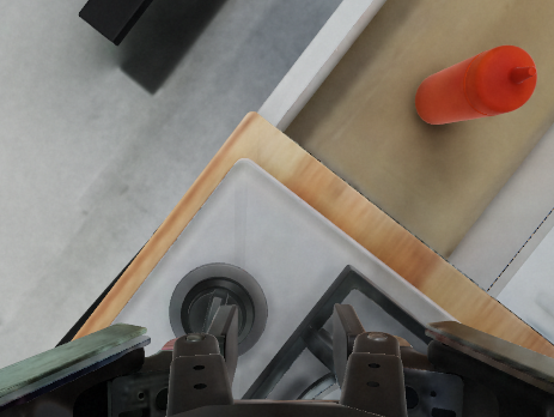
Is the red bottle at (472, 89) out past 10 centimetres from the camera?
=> Yes
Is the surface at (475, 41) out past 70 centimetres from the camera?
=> No
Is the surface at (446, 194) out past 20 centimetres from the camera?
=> Yes
